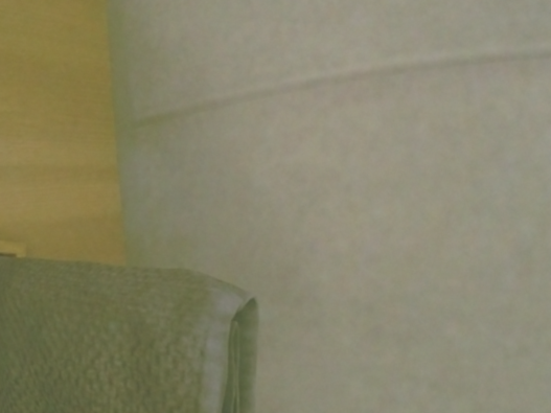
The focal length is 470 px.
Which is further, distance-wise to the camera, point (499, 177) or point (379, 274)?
point (379, 274)

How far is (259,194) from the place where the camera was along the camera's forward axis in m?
0.418

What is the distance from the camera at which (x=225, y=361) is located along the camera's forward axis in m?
0.146

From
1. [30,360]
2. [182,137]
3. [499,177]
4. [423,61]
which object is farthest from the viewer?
[182,137]

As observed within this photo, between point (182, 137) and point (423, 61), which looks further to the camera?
point (182, 137)

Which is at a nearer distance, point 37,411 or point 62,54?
point 37,411

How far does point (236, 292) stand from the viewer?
170mm

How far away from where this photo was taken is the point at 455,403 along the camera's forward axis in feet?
1.113

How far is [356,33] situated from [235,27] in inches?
4.46

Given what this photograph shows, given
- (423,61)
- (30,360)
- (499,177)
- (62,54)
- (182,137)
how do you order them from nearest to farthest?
(30,360), (499,177), (423,61), (62,54), (182,137)

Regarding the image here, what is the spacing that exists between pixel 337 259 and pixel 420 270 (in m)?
0.071

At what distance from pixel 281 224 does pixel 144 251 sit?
16.4 centimetres

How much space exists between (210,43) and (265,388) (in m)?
0.329

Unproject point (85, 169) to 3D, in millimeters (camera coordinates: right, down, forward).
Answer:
(-168, -35, 394)

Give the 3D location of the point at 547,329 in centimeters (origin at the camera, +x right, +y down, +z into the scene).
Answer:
(20.9, 8.3, 30.9)

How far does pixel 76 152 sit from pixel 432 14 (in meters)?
0.319

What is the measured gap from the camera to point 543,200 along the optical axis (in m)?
0.312

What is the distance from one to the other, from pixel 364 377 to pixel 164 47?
36.4cm

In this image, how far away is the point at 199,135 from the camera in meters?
0.446

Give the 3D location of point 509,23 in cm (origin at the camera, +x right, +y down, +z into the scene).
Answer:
(18.1, -14.0, 31.4)

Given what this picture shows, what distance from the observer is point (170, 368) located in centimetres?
14.2

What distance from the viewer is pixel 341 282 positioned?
1.264 ft

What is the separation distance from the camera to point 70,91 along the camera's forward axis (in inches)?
15.12
